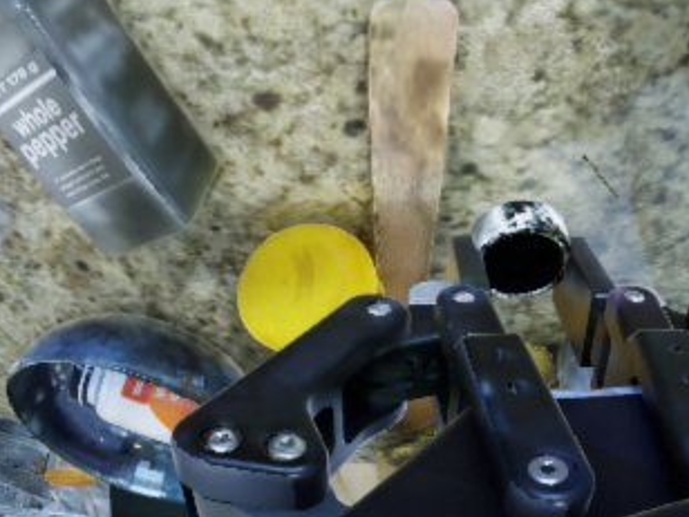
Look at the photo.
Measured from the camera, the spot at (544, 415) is 8.3 centimeters away.
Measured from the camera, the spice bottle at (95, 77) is 21.1 centimeters away.
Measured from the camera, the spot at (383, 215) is 28.9 centimeters away.
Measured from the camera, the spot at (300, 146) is 27.6 centimeters away.
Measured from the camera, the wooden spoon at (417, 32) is 22.1 centimeters away.
